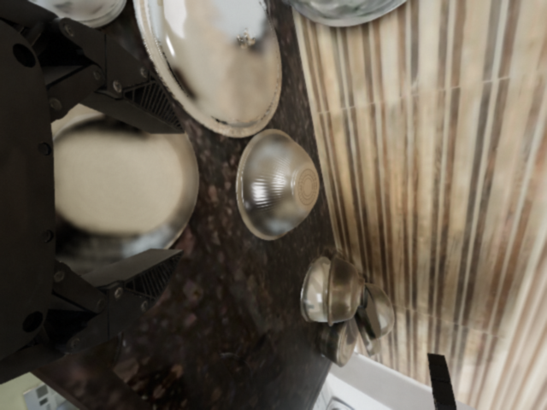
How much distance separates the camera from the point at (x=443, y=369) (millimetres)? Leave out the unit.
391

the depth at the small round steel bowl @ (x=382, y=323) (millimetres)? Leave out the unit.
479

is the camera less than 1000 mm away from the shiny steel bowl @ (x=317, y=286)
Yes

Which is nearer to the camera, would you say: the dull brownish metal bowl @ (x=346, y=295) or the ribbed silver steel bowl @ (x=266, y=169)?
ribbed silver steel bowl

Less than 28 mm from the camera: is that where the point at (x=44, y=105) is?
No

